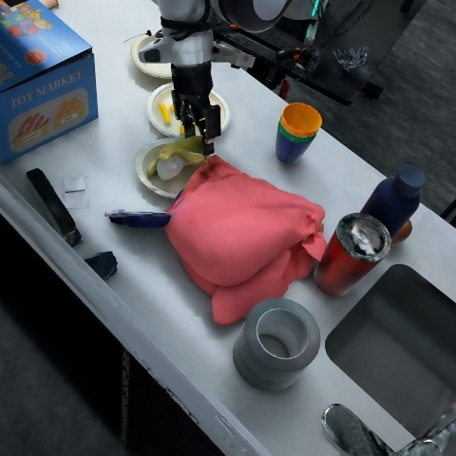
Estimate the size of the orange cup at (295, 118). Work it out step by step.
True span ~ 7.9 cm
Endpoints: (282, 114), (320, 126)
Span in pixels = sqrt((320 - 282)**2 + (126 - 114)**2) = 40 px
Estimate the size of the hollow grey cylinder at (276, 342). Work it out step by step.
True span ~ 12.3 cm
Endpoints: (256, 374), (301, 306)
Span in pixels = sqrt((301 - 256)**2 + (374 - 306)**2) = 82 px
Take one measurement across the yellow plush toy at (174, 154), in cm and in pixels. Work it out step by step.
True span ~ 5.6 cm
Endpoints: (169, 143), (180, 169)
Span in pixels = sqrt((180 - 169)**2 + (169 - 143)**2) = 28 px
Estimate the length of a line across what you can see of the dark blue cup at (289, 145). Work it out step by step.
True span ~ 6.4 cm
Endpoints: (275, 141), (305, 151)
Span in pixels = sqrt((305 - 275)**2 + (151 - 141)**2) = 32 px
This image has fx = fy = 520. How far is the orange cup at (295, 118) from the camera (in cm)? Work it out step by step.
Distance = focal length * true span / span in pixels = 520 * 7.9 / 40 = 102.7 cm
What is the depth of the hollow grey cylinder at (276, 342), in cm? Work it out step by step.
Distance = focal length * true span / span in pixels = 520 * 12.3 / 82 = 78.0 cm
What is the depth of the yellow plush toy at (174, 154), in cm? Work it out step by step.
Distance = focal length * true span / span in pixels = 520 * 5.6 / 28 = 104.0 cm
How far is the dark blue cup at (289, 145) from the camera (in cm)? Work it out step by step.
Distance = focal length * true span / span in pixels = 520 * 6.4 / 32 = 104.0 cm
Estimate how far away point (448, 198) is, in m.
2.295
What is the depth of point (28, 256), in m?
1.115
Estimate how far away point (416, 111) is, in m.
2.589
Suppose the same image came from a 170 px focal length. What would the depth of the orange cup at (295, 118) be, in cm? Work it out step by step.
Distance = focal length * true span / span in pixels = 170 * 7.9 / 40 = 33.6 cm
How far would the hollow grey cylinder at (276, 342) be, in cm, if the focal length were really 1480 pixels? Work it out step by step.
Distance = focal length * true span / span in pixels = 1480 * 12.3 / 82 = 222.0 cm
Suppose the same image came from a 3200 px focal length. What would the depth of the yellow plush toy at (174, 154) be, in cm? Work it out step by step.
Distance = focal length * true span / span in pixels = 3200 * 5.6 / 28 = 640.0 cm
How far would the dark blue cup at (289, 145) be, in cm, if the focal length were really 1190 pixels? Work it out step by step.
Distance = focal length * true span / span in pixels = 1190 * 6.4 / 32 = 238.0 cm
